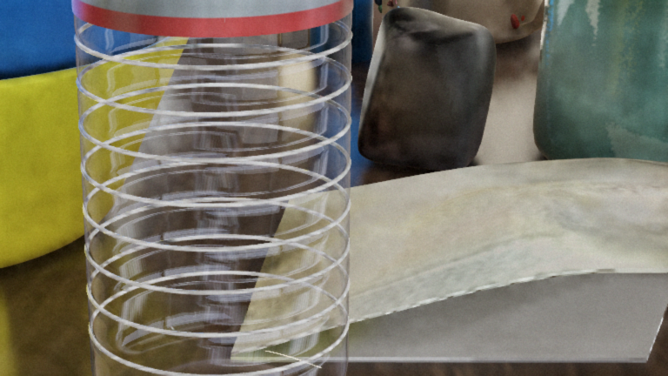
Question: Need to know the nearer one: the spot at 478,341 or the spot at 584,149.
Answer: The spot at 478,341

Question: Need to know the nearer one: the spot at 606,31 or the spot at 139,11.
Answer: The spot at 139,11

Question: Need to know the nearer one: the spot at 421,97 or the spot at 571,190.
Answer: The spot at 571,190

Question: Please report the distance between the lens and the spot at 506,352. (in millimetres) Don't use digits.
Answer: Four hundred two millimetres

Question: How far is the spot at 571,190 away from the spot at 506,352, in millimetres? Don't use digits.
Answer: Fifty-six millimetres

